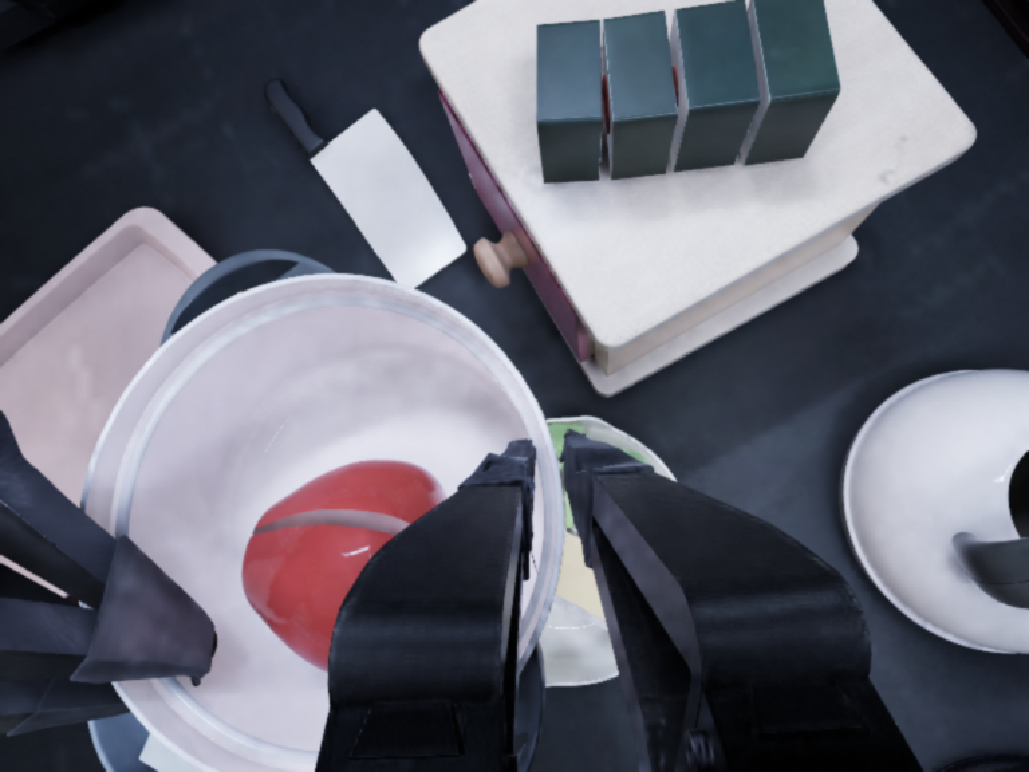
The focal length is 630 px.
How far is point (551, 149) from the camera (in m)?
0.206
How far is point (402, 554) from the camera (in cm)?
8.9
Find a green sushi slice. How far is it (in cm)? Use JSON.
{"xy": [633, 75], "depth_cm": 19.2}
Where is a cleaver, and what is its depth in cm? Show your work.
Position in the image: (359, 166)
Edges: (332, 191), (401, 141)
Span in the image = √((401 - 332)² + (191 - 141)²) = 85 px
Actual span ≈ 4.9 cm
Depth = focal length · actual span / span in the image = 630 · 4.9 / 85 = 36.3 cm
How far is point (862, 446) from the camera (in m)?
0.285
